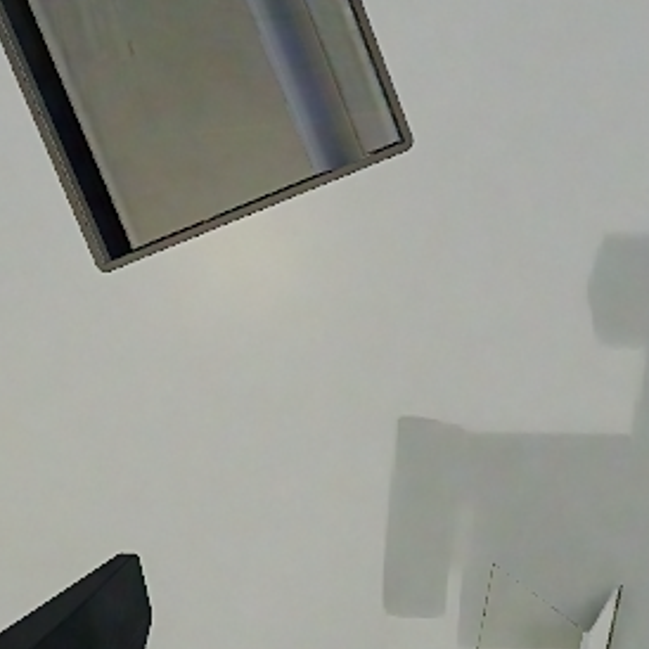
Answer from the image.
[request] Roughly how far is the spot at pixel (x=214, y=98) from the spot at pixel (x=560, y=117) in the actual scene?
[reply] 11.3 cm
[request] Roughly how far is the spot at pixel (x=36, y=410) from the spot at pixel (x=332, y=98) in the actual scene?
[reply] 15.1 cm
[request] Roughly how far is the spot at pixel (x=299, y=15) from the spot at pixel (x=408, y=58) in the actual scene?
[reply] 4.2 cm
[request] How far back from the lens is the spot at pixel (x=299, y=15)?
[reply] 25.1 cm
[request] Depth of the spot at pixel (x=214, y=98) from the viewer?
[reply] 24.7 cm
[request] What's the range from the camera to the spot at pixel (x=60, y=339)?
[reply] 26.4 cm
